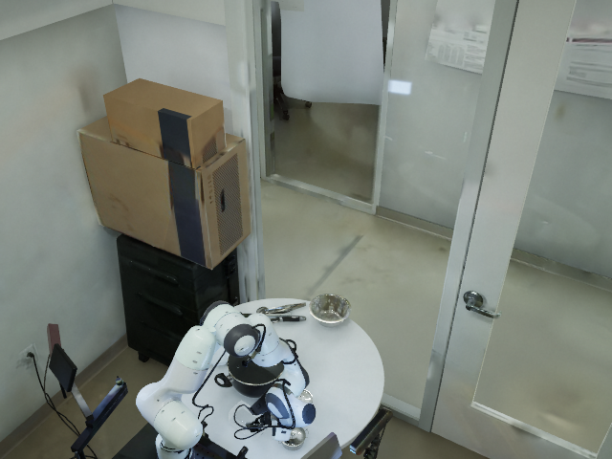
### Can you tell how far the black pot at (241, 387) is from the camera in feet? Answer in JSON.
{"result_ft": 8.1}

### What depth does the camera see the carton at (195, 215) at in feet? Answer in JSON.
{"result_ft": 8.9}

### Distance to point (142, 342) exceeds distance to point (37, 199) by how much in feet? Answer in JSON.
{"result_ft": 2.3}

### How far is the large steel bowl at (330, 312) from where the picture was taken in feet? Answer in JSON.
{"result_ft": 9.6}

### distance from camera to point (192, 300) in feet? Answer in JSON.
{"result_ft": 9.9}

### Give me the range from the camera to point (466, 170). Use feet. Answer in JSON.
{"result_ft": 7.6}

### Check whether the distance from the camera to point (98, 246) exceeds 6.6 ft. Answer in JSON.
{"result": true}

